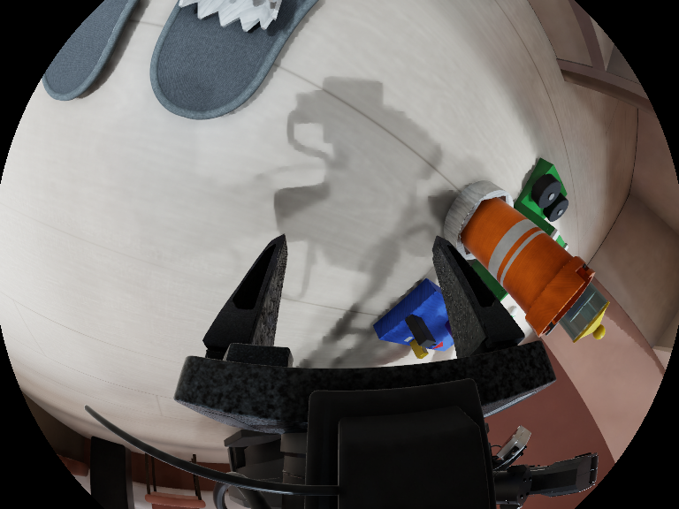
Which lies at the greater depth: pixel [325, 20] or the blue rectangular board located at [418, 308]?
the blue rectangular board located at [418, 308]
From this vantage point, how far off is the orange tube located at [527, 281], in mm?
160mm
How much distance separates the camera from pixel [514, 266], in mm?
174mm
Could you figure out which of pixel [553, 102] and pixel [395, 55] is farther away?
pixel [553, 102]
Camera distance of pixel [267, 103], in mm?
136mm
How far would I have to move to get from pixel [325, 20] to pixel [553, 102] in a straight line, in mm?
305mm
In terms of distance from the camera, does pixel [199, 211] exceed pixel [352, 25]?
yes
